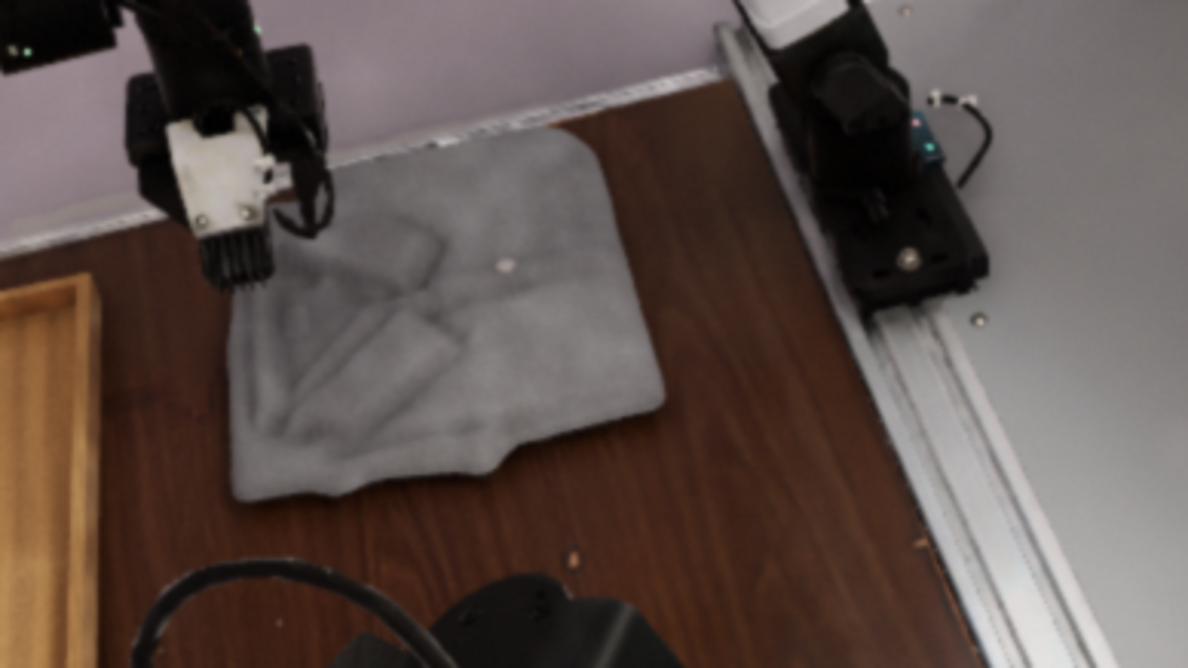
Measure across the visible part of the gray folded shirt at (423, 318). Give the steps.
Real size ≈ 24.2 cm
Edge pixels: (227, 358), (630, 277)
Apparent size = sqrt((630 - 227)^2 + (358 - 277)^2) = 411 px
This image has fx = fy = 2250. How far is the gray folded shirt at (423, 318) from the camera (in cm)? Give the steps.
Distance from the camera = focal length * real size / apparent size = 2250 * 24.2 / 411 = 132.5 cm
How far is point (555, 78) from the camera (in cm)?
155.0
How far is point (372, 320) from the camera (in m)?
1.330
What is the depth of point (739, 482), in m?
1.229
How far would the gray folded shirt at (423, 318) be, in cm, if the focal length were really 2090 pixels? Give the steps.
Distance from the camera = focal length * real size / apparent size = 2090 * 24.2 / 411 = 123.1 cm
